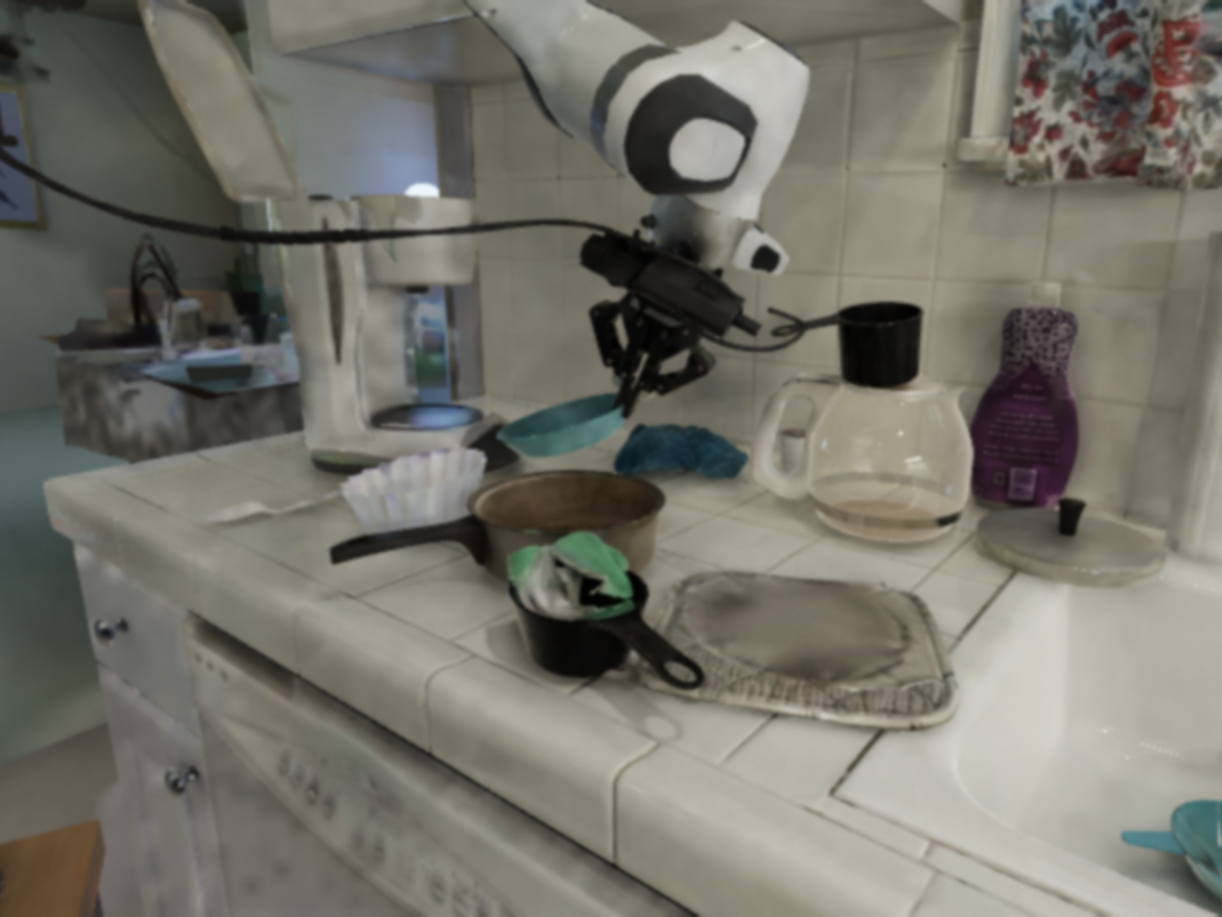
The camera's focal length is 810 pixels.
Would the glass coffee carafe near [904, 438] make it through a 9.3 inches-wide passage?
yes
Is the blue cloth near [665, 438] or the pot holder near [842, 642] the nearer one?
the pot holder
Which of these is closer to the viewer: the teal dish near [556, 434] or the green cloth near [527, 574]?
the green cloth
What is the Euclidean distance between the pot holder near [842, 642] and the glass coffee carafe near [904, 438]? Use inches. Round it. Don't use digits.
nine inches
From the image, estimate how long the glass coffee carafe near [904, 438] really is. Use inches. Round it. Don't use digits.
eight inches
